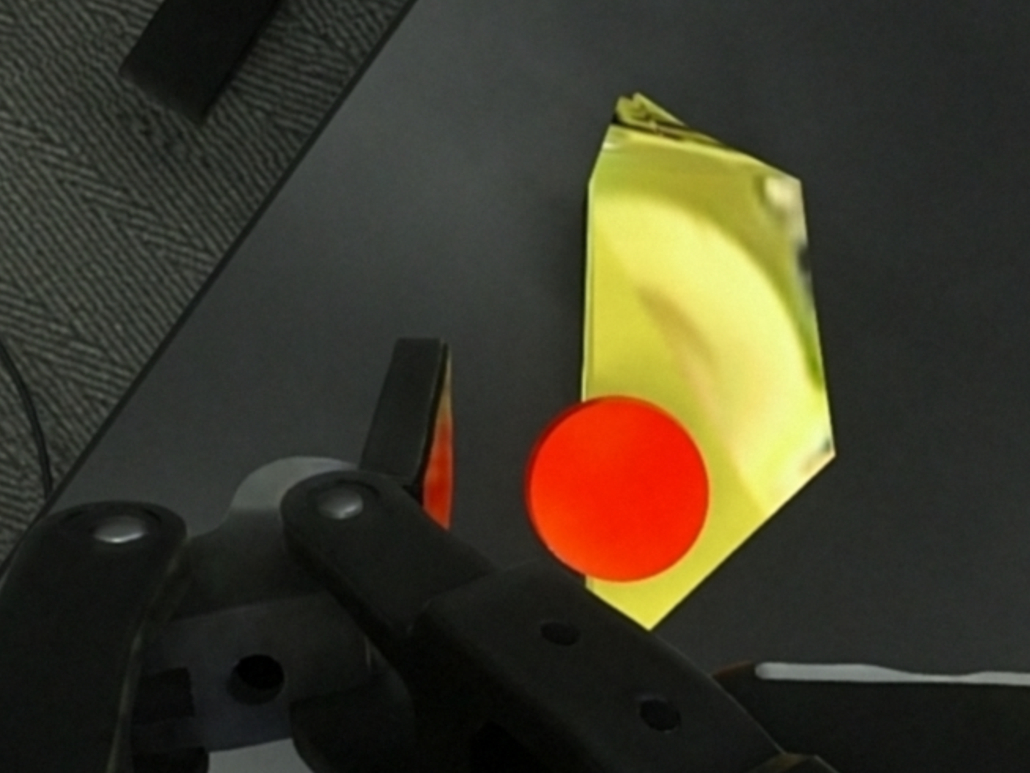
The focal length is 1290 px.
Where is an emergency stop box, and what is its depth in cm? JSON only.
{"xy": [722, 298], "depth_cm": 24.3}
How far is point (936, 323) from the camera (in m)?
0.304
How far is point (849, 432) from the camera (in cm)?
30.3
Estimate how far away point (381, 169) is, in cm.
30.5
